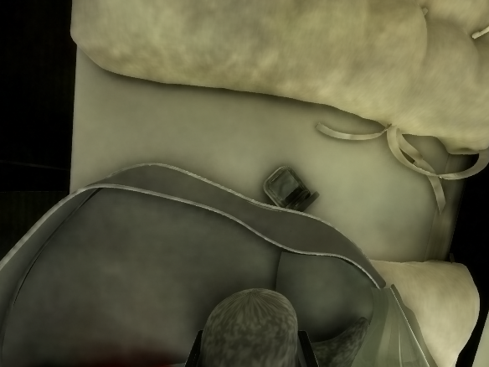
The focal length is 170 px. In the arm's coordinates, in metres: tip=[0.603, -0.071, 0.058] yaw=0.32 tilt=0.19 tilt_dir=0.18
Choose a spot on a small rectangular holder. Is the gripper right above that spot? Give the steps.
Small rectangular holder: at (290, 186)
Where the gripper would land: (247, 318)
Offset right in the image ~ 0.060 m
Offset up in the image ~ 0.104 m
Image right, in the arm's axes = (cos(yaw), sin(yaw)) = (cos(0.32), sin(0.32)) = (0.949, 0.315)
Image up, in the arm's axes = (-sin(yaw), cos(yaw)) = (-0.315, 0.949)
Move = offset right * image right + offset up * image up = 0.060 * (0.949, 0.315) + 0.104 * (-0.315, 0.949) = (0.024, 0.118) m
Goal = tip + move = (0.603, -0.071) + (0.024, 0.118) = (0.627, 0.047) m
Length of the move = sqrt(0.024**2 + 0.118**2) = 0.120 m
Lined up (within 0.02 m)? 0.120 >= 0.02, so no
